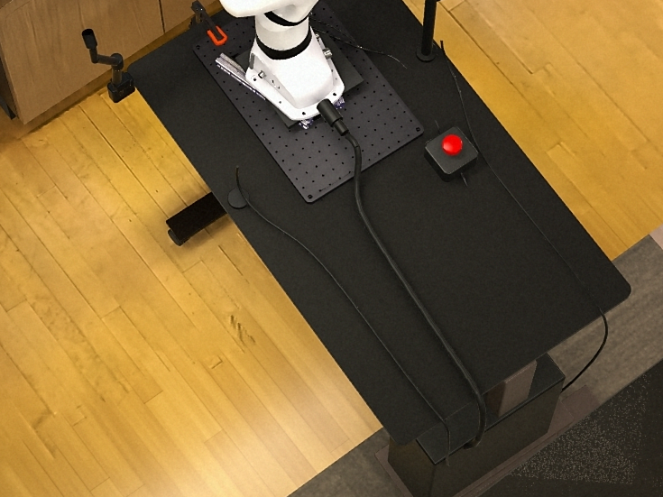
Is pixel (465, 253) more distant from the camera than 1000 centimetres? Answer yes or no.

no

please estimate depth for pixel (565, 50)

547 centimetres

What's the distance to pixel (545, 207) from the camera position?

444 centimetres

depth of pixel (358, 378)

429 centimetres

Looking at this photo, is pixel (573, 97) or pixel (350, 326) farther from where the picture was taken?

pixel (573, 97)

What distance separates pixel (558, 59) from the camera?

546 centimetres

